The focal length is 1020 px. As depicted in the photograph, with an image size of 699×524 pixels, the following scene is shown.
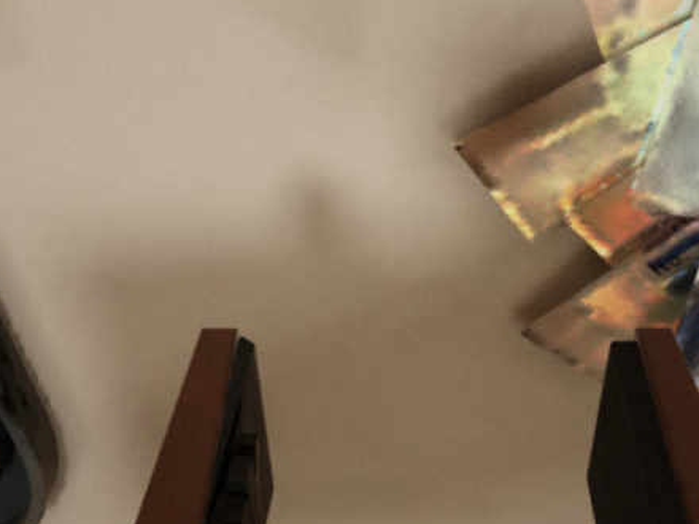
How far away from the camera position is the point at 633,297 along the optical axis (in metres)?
0.18

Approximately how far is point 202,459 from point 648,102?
0.09 metres

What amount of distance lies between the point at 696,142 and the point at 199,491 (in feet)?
0.32

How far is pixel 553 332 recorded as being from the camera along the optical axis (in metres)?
0.19

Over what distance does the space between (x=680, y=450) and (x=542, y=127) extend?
69 millimetres

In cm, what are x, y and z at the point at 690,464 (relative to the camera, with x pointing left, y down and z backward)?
(-3.5, 2.1, -10.2)

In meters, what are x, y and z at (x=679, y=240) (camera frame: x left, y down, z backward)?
(-0.056, -0.004, -0.170)

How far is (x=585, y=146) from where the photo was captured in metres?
0.16

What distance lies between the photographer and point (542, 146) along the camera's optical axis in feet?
0.53

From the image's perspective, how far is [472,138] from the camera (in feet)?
0.53

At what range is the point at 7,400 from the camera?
0.19 metres

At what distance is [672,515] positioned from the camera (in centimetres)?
9.8

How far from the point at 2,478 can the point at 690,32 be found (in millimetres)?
159

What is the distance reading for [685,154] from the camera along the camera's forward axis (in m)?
0.16

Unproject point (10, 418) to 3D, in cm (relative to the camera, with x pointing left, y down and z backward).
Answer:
(6.2, 2.9, -19.1)

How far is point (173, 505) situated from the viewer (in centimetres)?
10.0

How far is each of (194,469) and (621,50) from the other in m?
0.09
